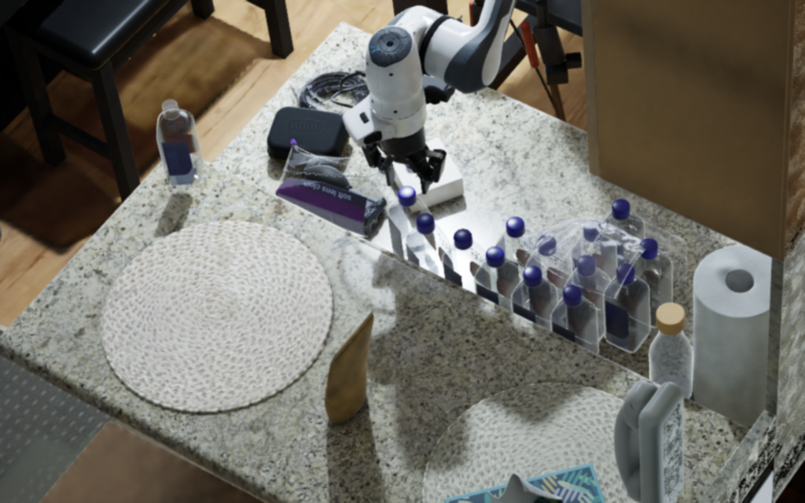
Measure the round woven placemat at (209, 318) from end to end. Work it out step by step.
Real span ≈ 38.4 cm
Opposite edges: (105, 353), (329, 279)
Apparent span = √((329 − 105)² + (353 − 279)²) = 236 px
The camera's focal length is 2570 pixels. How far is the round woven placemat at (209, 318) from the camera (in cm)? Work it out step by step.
Distance from the camera = focal length × real span / apparent span = 2570 × 38.4 / 236 = 418.2 cm
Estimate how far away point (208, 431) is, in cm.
404.6
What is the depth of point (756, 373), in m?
3.99
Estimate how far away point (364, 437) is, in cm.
401.3
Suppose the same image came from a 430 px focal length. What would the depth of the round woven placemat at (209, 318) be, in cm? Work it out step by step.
Distance from the camera = focal length × real span / apparent span = 430 × 38.4 / 236 = 70.0 cm
